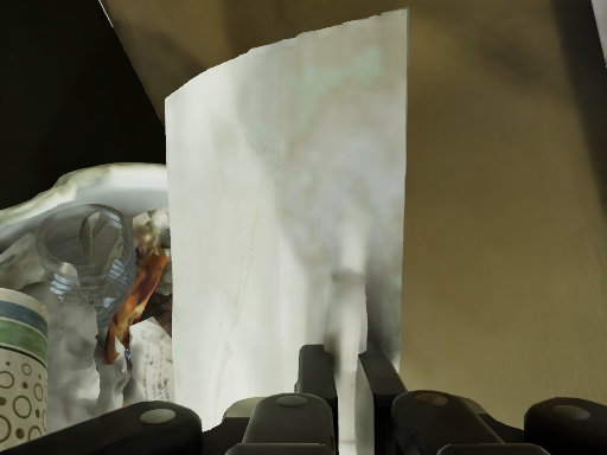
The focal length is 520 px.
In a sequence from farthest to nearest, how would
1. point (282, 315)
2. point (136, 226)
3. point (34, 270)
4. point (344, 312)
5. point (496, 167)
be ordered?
point (136, 226)
point (34, 270)
point (496, 167)
point (282, 315)
point (344, 312)

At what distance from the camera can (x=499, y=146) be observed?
242 mm

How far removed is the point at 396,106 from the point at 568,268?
172 millimetres

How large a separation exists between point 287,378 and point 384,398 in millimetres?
66

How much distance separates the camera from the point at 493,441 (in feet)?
0.210

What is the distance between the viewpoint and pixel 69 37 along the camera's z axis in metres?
0.541

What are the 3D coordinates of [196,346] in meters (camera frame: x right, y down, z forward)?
(-0.046, 0.051, 0.223)

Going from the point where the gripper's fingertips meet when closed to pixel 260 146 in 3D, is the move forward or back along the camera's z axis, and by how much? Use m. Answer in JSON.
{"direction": "forward", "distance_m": 0.035}

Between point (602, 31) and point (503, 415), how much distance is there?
282mm

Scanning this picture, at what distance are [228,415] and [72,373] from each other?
0.992 feet

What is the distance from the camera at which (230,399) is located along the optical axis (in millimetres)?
190

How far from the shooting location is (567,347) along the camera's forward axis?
27.1 cm

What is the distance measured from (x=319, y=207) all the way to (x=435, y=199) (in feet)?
0.598

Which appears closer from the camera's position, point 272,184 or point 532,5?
point 272,184

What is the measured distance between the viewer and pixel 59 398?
0.339 meters

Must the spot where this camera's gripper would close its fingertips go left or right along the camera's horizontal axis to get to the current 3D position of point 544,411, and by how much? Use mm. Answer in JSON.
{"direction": "right", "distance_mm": 25}

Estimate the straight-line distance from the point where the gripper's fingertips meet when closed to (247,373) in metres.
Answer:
0.063

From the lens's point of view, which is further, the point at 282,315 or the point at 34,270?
the point at 34,270

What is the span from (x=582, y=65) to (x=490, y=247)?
0.112 metres

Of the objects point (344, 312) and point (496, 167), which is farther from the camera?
point (496, 167)

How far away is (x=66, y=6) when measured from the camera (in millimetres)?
538

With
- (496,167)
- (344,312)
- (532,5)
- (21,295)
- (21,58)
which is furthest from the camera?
(21,58)

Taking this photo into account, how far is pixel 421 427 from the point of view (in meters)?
0.068

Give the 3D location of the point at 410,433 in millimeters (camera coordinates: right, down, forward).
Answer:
(14, 27, 68)

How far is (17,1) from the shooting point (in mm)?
515

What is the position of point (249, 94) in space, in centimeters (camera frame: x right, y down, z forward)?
(-1.7, -4.2, 16.4)

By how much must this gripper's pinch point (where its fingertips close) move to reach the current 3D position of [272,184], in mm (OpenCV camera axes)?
(-18, -50, 27)
